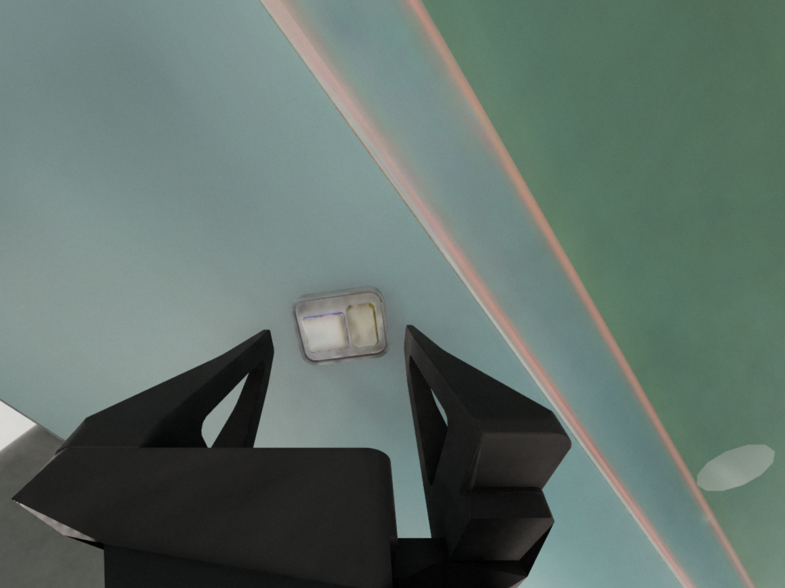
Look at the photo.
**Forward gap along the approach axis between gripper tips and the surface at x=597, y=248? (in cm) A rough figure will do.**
2 cm.

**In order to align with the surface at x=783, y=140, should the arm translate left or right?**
Right.

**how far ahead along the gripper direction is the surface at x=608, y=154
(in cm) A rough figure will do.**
3 cm.

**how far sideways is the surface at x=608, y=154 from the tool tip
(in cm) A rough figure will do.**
Right: 11 cm.

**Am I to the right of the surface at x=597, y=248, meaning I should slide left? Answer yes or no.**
No.

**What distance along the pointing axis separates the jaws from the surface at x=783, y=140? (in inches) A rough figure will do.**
1 in.

